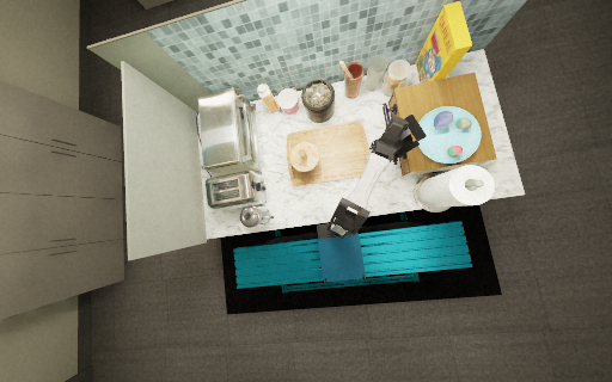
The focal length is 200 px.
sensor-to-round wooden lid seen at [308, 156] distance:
942 mm
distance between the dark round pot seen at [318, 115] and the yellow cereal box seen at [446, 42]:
569 mm
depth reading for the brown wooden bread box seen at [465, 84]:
870 mm
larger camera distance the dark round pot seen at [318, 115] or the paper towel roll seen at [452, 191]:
The dark round pot
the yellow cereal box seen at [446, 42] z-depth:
769 mm
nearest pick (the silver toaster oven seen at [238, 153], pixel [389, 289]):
The silver toaster oven seen at [238, 153]
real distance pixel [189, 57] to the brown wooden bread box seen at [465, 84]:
1202 mm
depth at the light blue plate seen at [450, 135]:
855 mm
